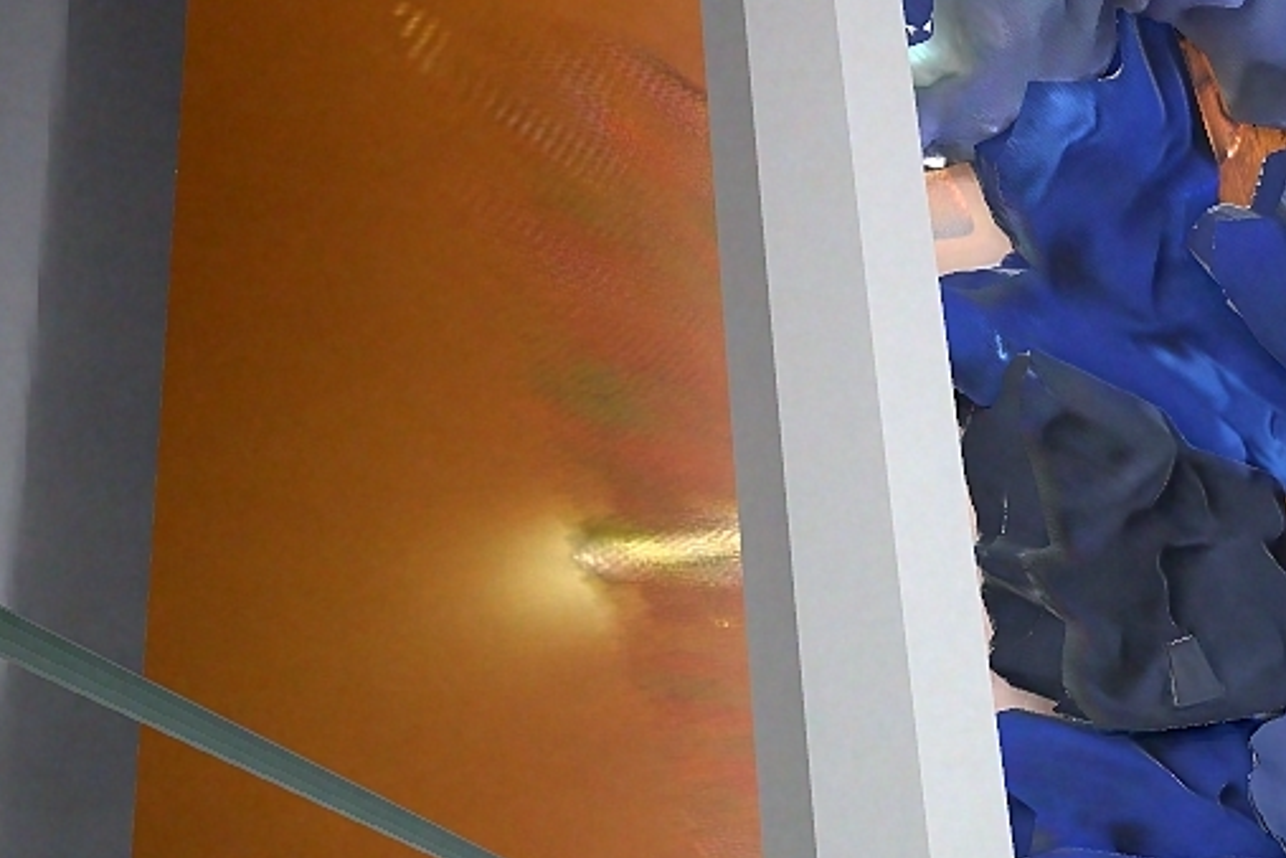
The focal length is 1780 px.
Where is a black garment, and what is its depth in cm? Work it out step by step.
Position in the image: (1175, 597)
Endpoints: (1139, 398), (1182, 725)
Apparent size = √((1182 - 1139)² + (725 - 398)²) = 330 px
Actual size ≈ 43.5 cm
Distance from the camera = focal length × actual size / apparent size = 1780 × 43.5 / 330 = 234.6 cm
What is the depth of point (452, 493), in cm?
254.8
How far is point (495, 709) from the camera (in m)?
2.405
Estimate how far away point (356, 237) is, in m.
2.756
